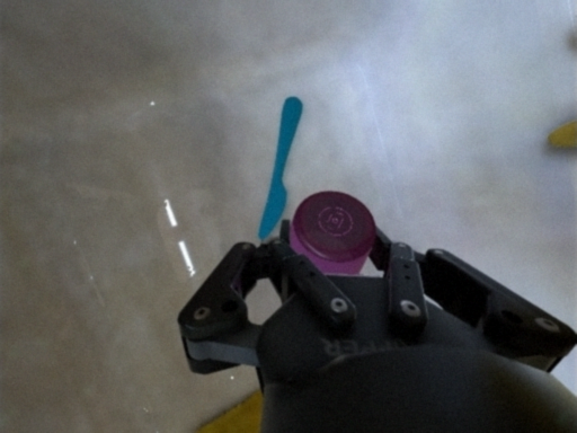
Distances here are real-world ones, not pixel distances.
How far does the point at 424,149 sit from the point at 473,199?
0.068 metres

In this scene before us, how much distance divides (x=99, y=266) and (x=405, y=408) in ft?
0.951

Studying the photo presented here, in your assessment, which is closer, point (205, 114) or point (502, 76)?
point (502, 76)

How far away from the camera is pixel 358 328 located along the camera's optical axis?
0.226ft

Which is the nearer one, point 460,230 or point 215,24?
point 215,24

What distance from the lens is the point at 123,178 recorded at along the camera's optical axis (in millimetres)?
213

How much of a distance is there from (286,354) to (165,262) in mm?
216

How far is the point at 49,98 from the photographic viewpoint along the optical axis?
17.5cm

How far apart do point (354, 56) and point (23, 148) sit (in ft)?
1.180

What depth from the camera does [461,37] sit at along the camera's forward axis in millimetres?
159

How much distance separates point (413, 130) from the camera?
217 mm

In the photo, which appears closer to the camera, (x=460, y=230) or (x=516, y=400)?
(x=516, y=400)

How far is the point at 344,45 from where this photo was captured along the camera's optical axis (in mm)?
225

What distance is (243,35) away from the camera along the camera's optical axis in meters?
0.181

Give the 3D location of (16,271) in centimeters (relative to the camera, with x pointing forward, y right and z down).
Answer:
(17.3, -24.0, 4.8)

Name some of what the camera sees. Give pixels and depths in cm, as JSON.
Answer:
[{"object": "blue plastic knife", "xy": [276, 197], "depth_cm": 23.7}]

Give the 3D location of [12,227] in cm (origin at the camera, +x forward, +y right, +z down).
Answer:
(18.0, -25.3, 1.0)

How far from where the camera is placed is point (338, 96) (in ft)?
0.810
